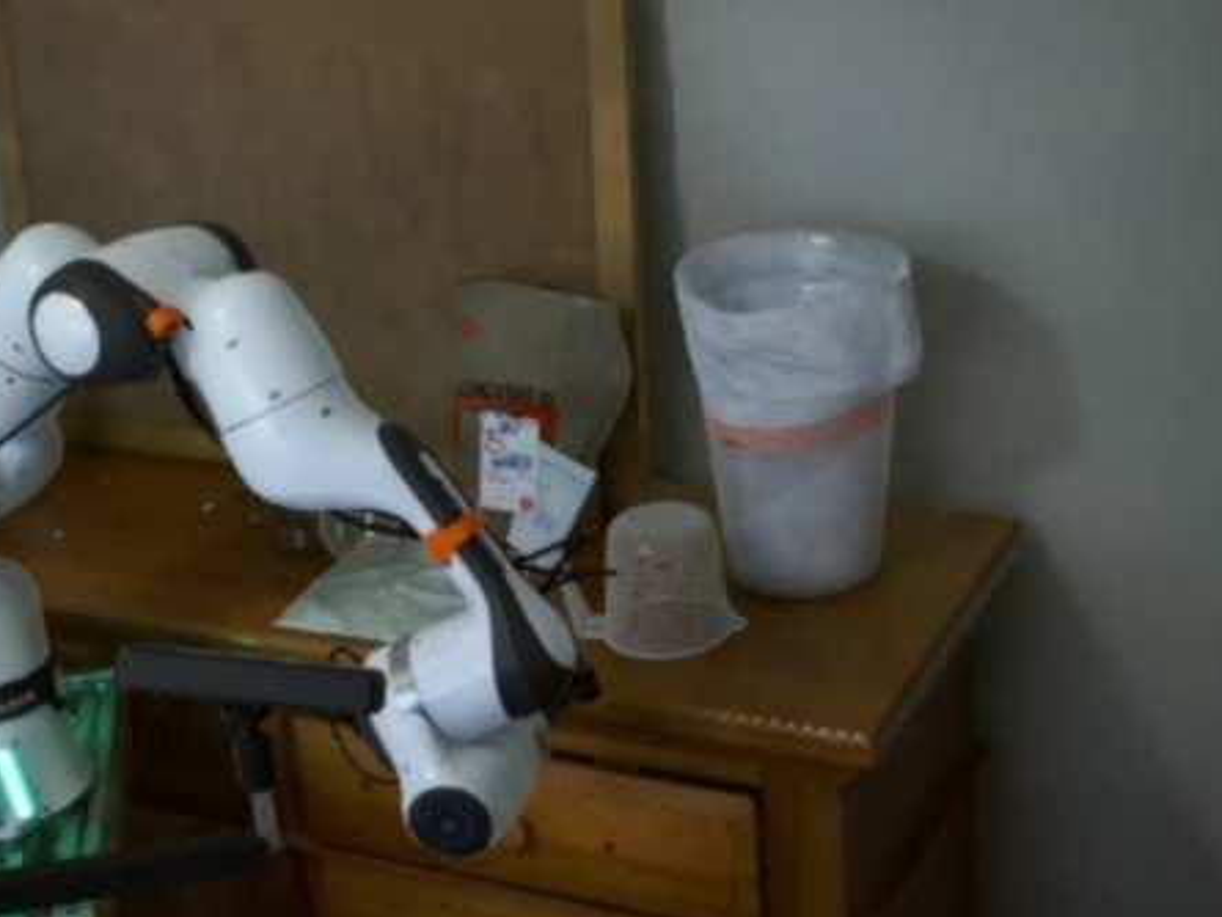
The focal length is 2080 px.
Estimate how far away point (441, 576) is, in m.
2.258
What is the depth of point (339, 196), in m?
2.426
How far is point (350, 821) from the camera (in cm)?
225.2
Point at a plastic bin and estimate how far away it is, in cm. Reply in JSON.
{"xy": [799, 497], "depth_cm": 205.7}
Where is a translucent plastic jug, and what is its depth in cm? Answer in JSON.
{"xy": [639, 620], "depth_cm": 202.4}
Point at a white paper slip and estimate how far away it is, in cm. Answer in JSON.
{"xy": [565, 486], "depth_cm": 223.7}
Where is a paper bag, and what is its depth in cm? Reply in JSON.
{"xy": [584, 370], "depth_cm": 222.4}
